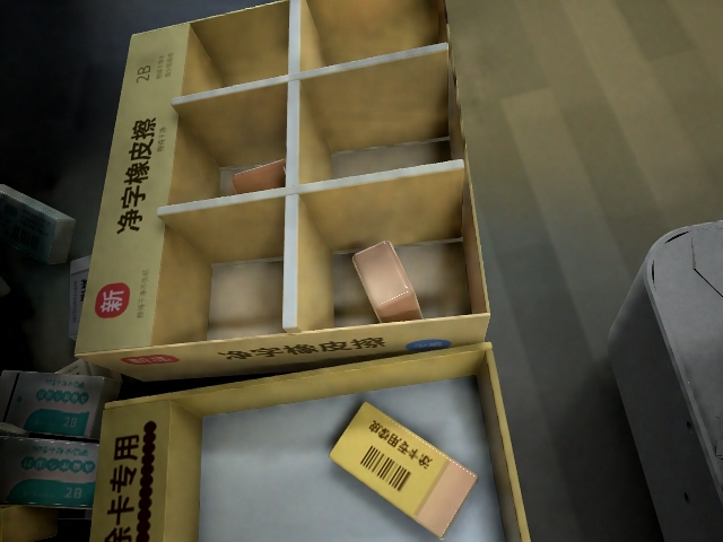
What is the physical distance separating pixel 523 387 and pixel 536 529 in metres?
0.159

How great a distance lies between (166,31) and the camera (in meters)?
0.296

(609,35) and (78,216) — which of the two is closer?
(78,216)

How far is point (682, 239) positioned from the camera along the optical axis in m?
0.510

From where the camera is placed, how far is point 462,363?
229 millimetres

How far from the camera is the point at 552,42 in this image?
0.961 metres

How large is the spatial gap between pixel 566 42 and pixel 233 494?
92.8 centimetres

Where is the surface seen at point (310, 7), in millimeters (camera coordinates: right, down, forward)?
(-25, -127, 287)

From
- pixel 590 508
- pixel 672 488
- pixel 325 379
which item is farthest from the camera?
pixel 590 508

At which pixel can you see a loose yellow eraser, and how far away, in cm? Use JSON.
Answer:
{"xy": [443, 488], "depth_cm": 21.8}

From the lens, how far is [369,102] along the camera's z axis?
264 millimetres

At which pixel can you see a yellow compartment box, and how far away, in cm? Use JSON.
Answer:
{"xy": [316, 226], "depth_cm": 24.9}

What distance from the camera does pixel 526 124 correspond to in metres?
0.901

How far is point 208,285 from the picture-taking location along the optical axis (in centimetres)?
28.0

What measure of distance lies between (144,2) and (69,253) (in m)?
0.190

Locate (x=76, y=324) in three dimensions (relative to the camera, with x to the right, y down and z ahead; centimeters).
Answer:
(-13.6, 2.6, 28.4)

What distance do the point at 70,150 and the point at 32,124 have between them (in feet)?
0.135

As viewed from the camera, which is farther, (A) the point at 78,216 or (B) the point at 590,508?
(B) the point at 590,508

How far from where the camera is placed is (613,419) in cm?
69.6

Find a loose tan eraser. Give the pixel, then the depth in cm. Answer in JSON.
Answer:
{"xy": [375, 264], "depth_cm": 21.5}
